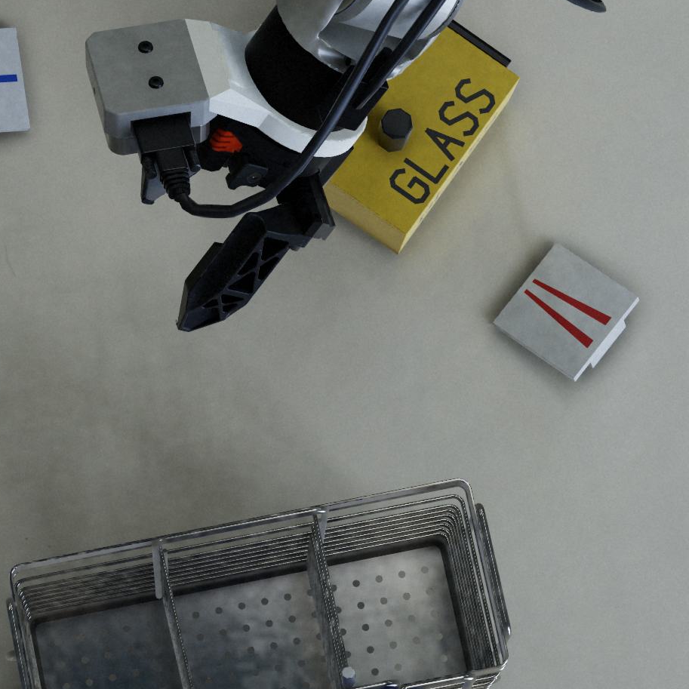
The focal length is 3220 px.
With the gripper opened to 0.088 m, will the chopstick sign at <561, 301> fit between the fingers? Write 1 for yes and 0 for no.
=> 1
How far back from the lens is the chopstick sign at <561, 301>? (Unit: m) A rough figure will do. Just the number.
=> 1.5
